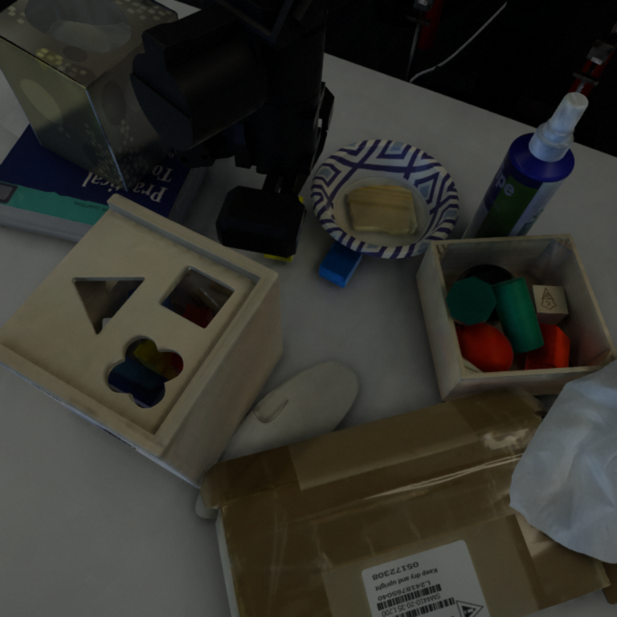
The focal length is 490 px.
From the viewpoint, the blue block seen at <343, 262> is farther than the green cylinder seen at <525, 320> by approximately 6.7 cm.
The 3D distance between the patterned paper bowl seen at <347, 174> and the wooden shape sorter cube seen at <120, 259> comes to 28.2 cm.
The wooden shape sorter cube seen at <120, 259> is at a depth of 34.5 cm.
